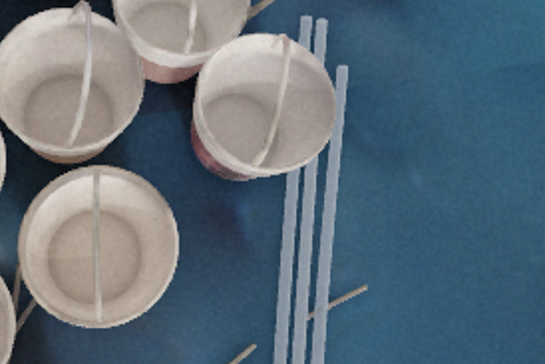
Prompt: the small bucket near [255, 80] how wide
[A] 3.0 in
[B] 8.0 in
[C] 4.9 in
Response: A

